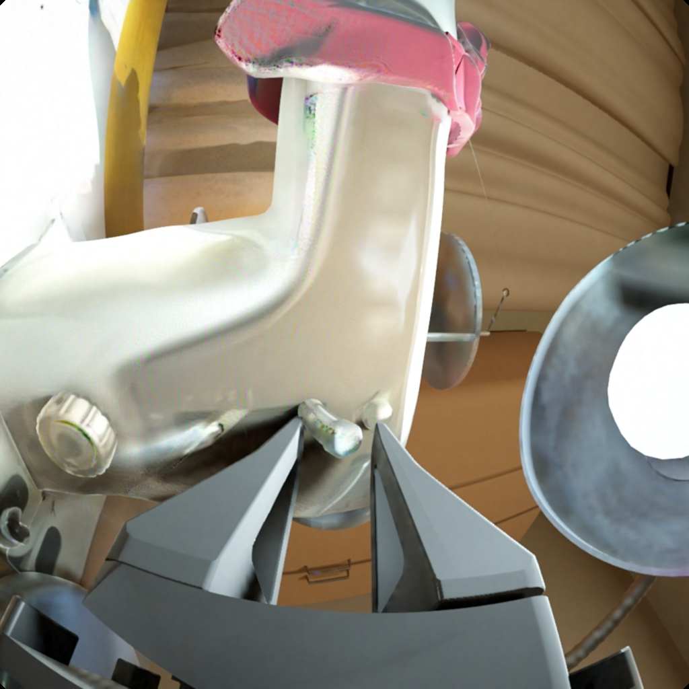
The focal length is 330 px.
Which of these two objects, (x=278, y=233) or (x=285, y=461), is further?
(x=278, y=233)

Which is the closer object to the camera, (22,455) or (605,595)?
(22,455)

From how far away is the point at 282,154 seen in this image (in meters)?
0.107

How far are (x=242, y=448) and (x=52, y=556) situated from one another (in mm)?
123

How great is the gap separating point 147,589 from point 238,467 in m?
0.038

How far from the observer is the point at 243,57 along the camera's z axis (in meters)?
0.072

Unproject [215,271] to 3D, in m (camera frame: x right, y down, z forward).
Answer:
(-0.041, -0.023, 0.099)

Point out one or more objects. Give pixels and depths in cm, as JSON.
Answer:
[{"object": "round machine dial", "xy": [66, 426], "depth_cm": 8.0}, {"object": "silver sewing machine lever", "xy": [328, 432], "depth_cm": 9.7}]

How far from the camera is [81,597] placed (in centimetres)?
8.2

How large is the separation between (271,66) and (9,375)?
13.8 cm

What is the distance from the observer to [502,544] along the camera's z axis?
45mm

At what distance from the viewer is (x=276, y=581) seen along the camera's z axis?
78 millimetres

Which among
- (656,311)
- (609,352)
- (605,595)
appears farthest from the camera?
(605,595)

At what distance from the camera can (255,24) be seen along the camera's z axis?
0.213ft

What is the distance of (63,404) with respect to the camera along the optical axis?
0.079 m

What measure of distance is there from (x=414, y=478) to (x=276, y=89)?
174 mm

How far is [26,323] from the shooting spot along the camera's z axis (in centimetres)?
7.8

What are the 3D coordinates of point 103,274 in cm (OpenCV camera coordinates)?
(-8.1, -2.4, 9.0)
